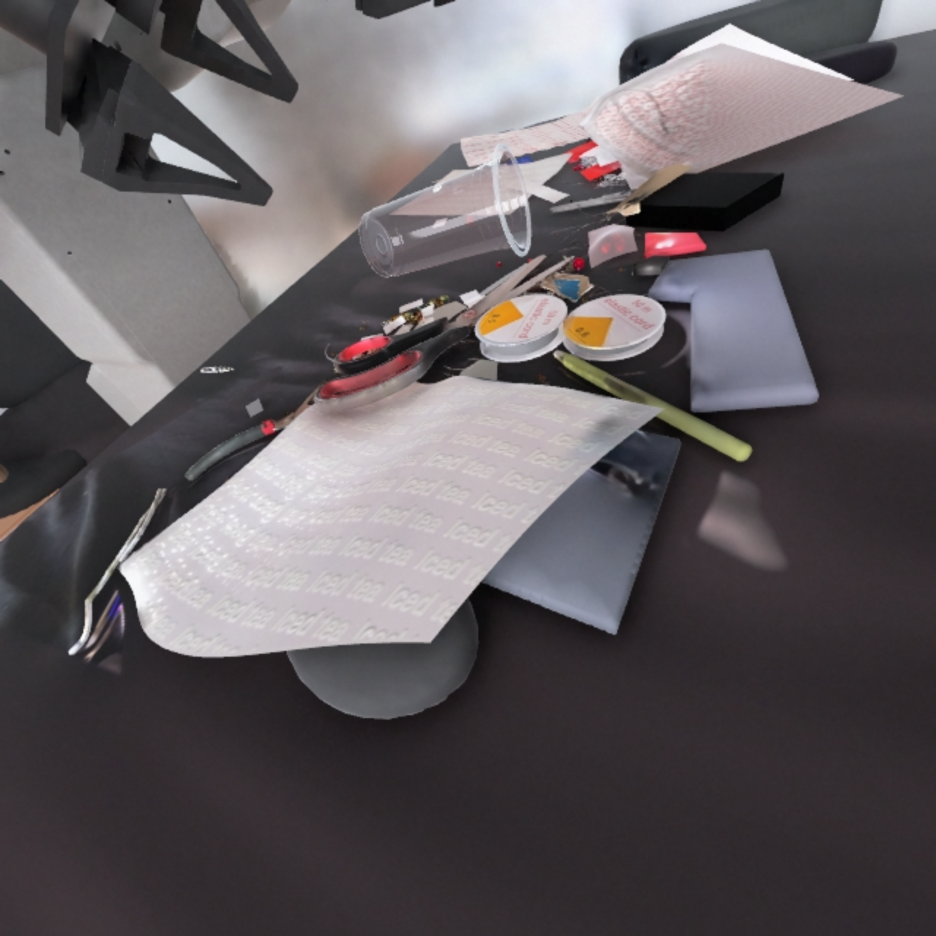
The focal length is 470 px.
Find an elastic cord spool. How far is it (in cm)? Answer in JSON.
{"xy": [606, 326], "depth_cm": 29.5}
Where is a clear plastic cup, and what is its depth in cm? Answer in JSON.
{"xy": [401, 242], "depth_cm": 41.9}
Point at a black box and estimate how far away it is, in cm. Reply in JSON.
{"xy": [723, 205], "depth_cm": 35.3}
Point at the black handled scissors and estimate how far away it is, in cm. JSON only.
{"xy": [440, 337], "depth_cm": 32.8}
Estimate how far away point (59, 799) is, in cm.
18.7
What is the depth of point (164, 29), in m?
0.282
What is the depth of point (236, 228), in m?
1.179
